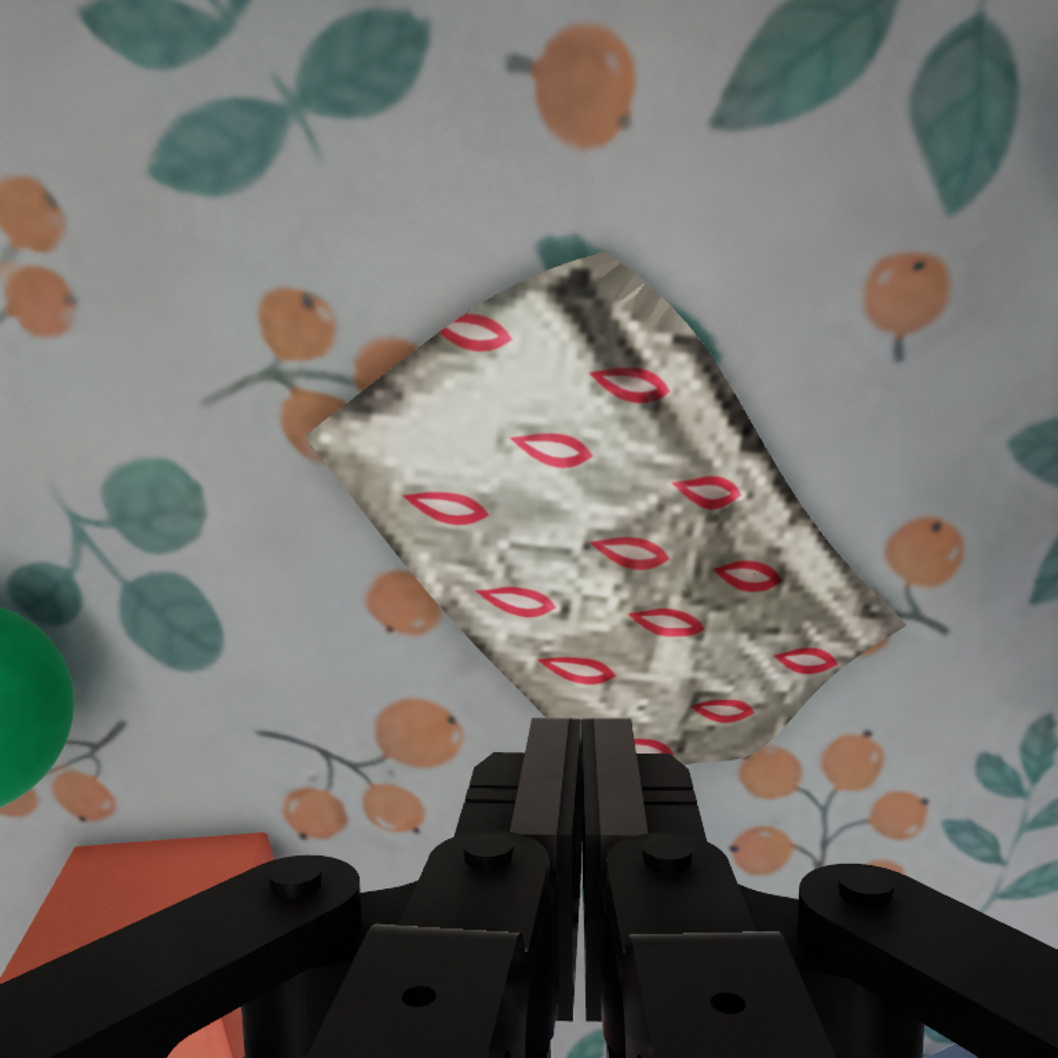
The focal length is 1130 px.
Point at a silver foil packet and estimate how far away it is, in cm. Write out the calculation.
Location: (580, 551)
Opposite edges: (471, 640), (751, 421)
Size in the image = √((751 - 471)² + (640 - 421)²) = 355 px
Actual size ≈ 10.6 cm
Depth = focal length × actual size / size in the image = 1130 × 10.6 / 355 = 33.7 cm
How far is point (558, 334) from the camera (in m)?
0.301
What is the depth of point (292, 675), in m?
0.356
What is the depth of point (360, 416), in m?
0.313
